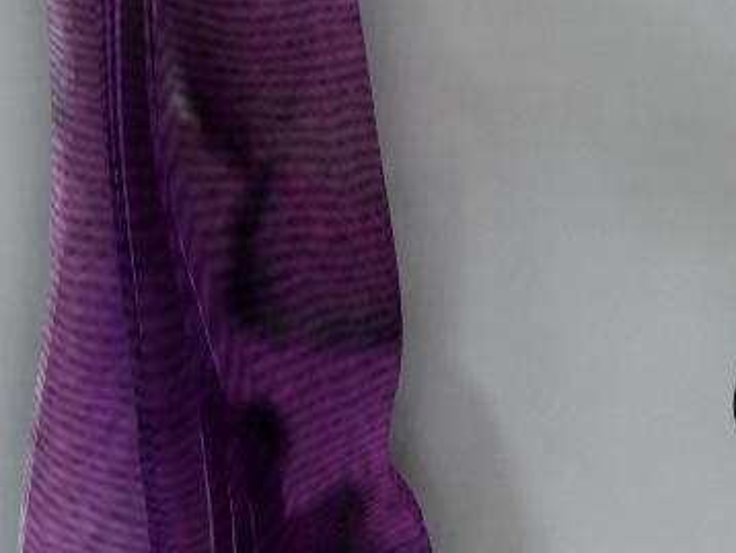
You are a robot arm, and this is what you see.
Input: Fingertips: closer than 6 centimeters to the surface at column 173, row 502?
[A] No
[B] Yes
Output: B
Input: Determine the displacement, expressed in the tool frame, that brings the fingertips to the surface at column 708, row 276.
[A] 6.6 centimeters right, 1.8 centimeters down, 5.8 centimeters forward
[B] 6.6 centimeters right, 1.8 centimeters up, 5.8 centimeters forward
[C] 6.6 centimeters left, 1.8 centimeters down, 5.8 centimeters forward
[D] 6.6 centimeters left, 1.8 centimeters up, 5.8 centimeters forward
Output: A
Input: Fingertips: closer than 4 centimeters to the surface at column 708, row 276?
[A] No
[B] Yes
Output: A
